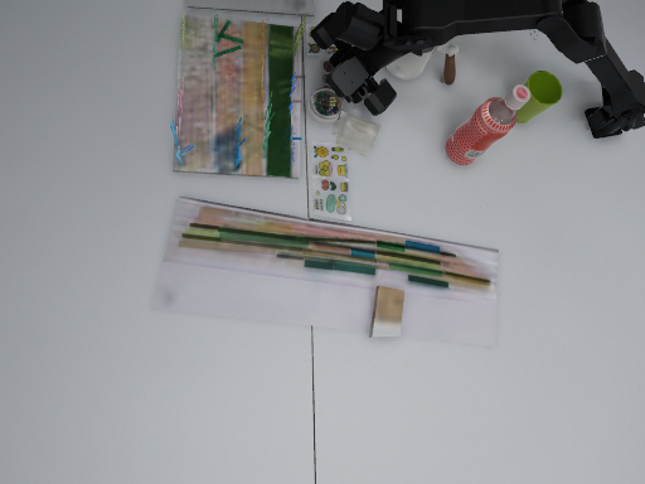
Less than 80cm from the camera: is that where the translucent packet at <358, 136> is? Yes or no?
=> no
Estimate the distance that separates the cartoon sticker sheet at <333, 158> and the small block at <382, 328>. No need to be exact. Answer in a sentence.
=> The distance of the cartoon sticker sheet at <333, 158> from the small block at <382, 328> is about 32cm.
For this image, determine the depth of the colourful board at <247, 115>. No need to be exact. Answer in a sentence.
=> The distance between the lens and the colourful board at <247, 115> is 107cm.
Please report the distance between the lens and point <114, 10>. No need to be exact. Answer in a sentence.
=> Relative to the camera, point <114, 10> sits at a depth of 108cm.
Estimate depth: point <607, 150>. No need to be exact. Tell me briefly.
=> Measured from the camera, point <607, 150> is 122cm away.
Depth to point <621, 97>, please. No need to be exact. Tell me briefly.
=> From the lens, point <621, 97> is about 108cm away.
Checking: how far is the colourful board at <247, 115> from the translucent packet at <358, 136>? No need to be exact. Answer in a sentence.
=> The 3D distance between the colourful board at <247, 115> and the translucent packet at <358, 136> comes to 21cm.
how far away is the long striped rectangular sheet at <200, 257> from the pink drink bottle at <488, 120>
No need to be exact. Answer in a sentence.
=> The Euclidean distance from the pink drink bottle at <488, 120> to the long striped rectangular sheet at <200, 257> measures 53cm.
